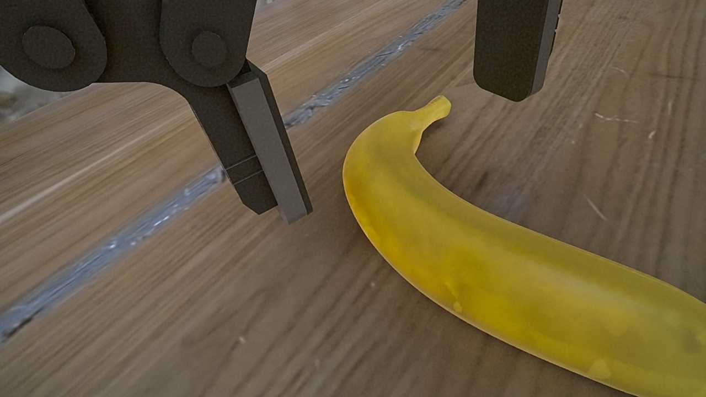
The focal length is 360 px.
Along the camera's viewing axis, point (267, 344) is 130 mm out.
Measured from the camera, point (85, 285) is 166 mm away.
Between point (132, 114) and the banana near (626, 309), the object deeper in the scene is point (132, 114).
